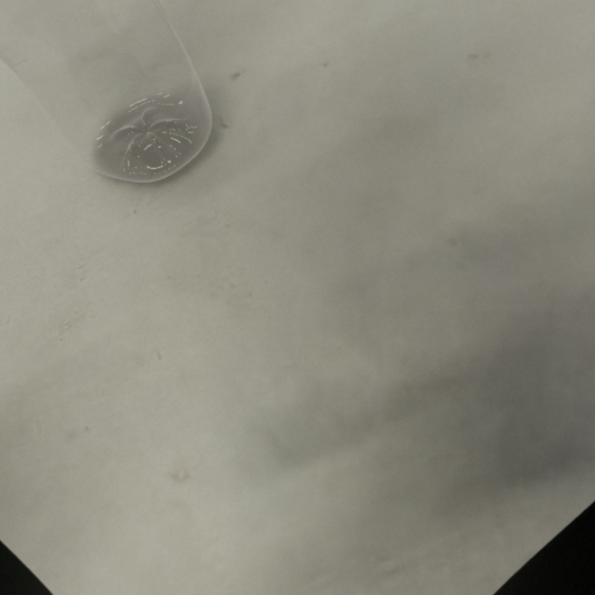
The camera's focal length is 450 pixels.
**Quick check: how far is the point at (70, 236) from the point at (209, 63)? Give it in centimeters. Round it.**
About 11 centimetres.

**Tell me whether the point at (70, 236) is closer to the camera than the point at (373, 444). Reply YES or NO.**
NO.

**Estimate how far from the lens the point at (72, 579) is. Give it in centimeters. Round it.**
About 14 centimetres.

**At what distance from the camera does the point at (330, 512) appear? Give it in centimeters. Round it.**
About 14 centimetres.

**So how far away from us is the point at (391, 52) in this picture? Give it in centimeters. Round it.**
About 22 centimetres.

**Report the point-to-point distance between the point at (330, 512) and the point at (391, 52). Give it in centimeters. Round it.**
About 20 centimetres.

**Which is the closer of the two, the point at (209, 63) or the point at (491, 571)?**
The point at (491, 571).

